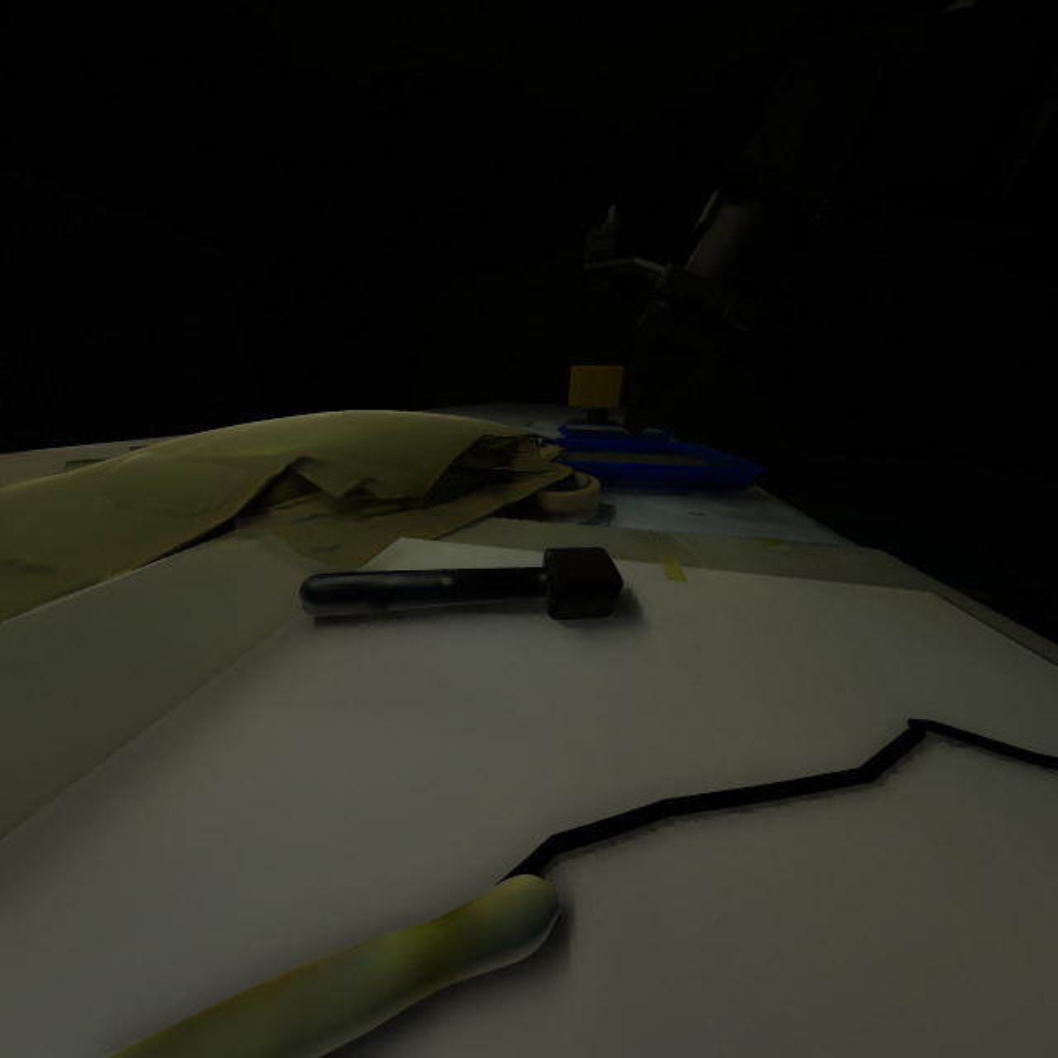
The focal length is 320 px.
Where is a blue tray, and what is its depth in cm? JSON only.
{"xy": [731, 463], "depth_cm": 43.4}
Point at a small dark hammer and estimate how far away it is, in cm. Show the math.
Location: (584, 584)
Edges: (302, 583), (623, 583)
Size in pixels = 623 − 302 = 321 px
Physical size ≈ 11.7 cm
Distance from the camera = focal length × physical size ÷ size in pixels = 320 × 11.7 ÷ 321 = 11.7 cm
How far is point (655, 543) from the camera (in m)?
0.193
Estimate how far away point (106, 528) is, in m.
0.202
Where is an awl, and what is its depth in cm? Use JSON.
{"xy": [372, 986], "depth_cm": 4.3}
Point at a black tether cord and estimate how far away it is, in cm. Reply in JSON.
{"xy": [843, 779], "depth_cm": 7.2}
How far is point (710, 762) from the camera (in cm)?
7.7
